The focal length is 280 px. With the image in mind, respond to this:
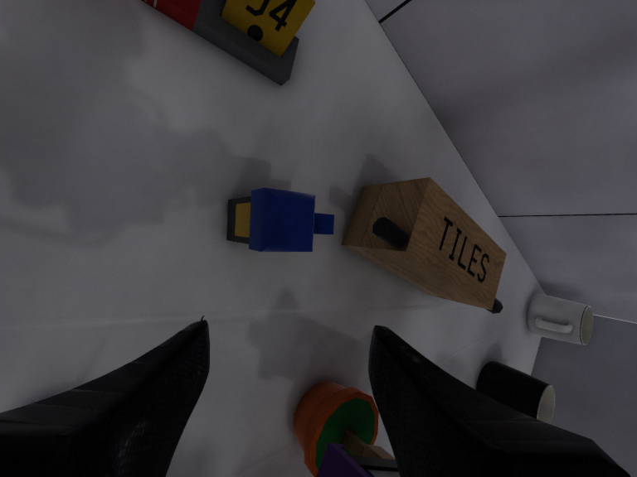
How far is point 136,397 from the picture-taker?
2.46 inches

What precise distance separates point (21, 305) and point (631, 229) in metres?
0.71

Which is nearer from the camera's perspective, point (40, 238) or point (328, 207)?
point (40, 238)

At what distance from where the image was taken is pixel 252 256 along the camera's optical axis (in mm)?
262

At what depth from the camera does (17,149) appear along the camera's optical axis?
0.16 meters

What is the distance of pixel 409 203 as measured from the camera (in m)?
0.28

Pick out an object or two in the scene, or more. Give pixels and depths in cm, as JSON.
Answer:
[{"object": "rack", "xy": [215, 28], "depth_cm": 21.5}, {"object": "white cup", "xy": [556, 320], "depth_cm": 62.9}, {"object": "tile box", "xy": [394, 242], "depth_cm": 25.6}, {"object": "blue boxy block", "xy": [246, 223], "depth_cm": 21.1}]

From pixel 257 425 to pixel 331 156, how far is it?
0.937 ft

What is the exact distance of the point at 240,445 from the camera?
26.6 cm

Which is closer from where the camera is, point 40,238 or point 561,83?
point 40,238

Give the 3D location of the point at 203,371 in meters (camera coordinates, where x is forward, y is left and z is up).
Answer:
(0.106, 0.045, -0.051)

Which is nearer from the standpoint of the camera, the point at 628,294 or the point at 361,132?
the point at 361,132

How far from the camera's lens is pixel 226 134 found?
0.24 metres

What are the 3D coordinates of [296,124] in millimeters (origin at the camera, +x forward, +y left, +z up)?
(283, 24, 114)

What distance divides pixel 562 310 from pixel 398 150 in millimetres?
538

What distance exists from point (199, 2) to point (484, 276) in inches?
15.27

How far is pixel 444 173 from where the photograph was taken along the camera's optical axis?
0.45m

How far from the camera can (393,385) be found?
0.09 meters
